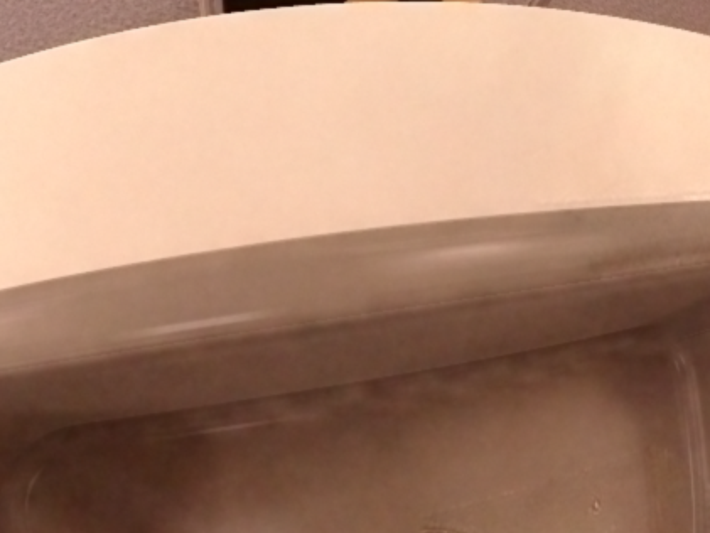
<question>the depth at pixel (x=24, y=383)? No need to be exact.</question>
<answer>0.07 m</answer>
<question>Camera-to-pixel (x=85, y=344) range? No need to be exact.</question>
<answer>0.07 m</answer>
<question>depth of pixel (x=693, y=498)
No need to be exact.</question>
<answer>0.15 m</answer>
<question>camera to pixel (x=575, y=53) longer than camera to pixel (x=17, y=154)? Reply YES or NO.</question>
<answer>YES</answer>
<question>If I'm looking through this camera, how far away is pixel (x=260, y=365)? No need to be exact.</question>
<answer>0.09 m</answer>
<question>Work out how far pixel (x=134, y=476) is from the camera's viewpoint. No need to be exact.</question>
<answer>0.12 m</answer>
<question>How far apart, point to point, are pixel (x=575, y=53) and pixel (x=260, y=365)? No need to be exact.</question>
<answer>0.09 m</answer>
